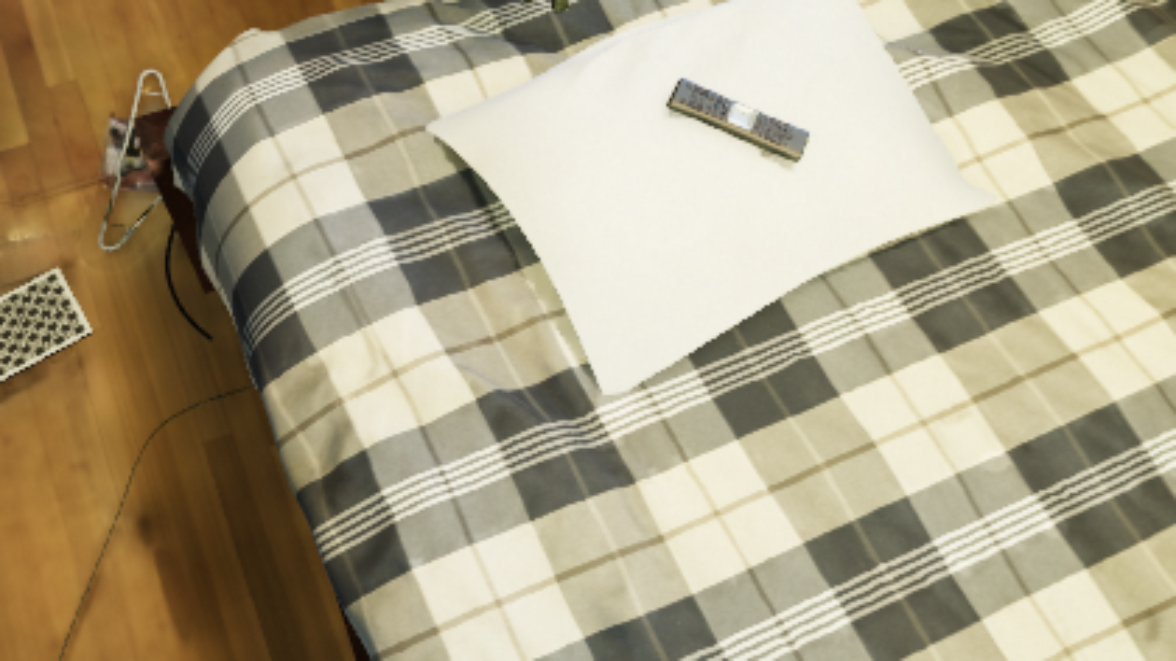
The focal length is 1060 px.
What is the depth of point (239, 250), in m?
1.419
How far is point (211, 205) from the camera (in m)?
1.481
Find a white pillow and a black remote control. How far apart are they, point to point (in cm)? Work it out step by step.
White pillow: at (606, 177), depth ≈ 135.1 cm
Black remote control: at (757, 124), depth ≈ 136.6 cm
Gap in the image plane ≈ 21.0 cm
Depth gap = 136.6 - 135.1 = 1.5 cm
Straight-line distance = √(gap in the image plane² + depth gap²) = √(21.0² + 1.5²) = 21.1 cm
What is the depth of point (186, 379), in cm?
200.4
